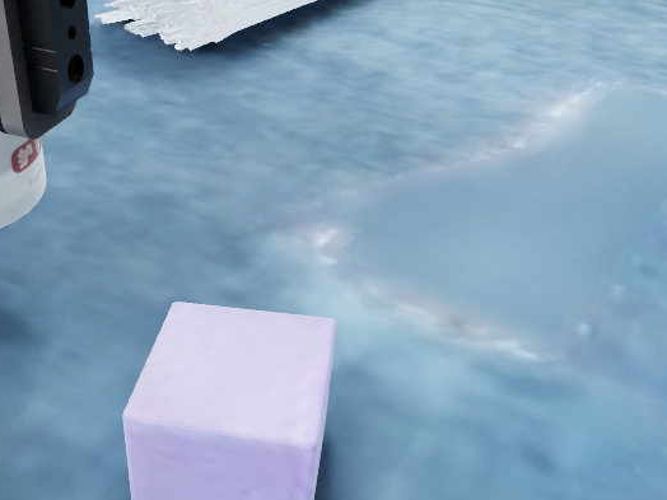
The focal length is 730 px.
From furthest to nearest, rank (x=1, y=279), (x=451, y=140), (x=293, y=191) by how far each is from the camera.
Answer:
(x=451, y=140), (x=293, y=191), (x=1, y=279)

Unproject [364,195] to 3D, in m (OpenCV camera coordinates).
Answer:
(0.012, -0.021, 0.278)

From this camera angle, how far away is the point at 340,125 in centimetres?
32.8

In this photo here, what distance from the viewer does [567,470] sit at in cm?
17.7

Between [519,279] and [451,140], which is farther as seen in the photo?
[451,140]

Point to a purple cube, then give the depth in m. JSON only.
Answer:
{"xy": [187, 433], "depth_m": 0.137}

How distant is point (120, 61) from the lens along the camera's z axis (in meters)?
0.364

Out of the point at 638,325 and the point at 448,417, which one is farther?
the point at 638,325

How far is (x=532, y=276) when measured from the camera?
9.59 inches

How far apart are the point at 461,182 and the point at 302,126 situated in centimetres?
7.6

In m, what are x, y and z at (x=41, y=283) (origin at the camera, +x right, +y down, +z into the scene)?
(-0.086, 0.010, 0.219)

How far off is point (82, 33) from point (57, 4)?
0.011 metres

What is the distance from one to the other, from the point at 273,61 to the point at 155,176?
0.134 metres

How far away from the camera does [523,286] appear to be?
0.782 ft

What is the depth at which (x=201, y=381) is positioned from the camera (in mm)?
145

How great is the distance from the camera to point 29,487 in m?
0.161

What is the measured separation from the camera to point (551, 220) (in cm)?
27.5

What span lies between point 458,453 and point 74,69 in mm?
126
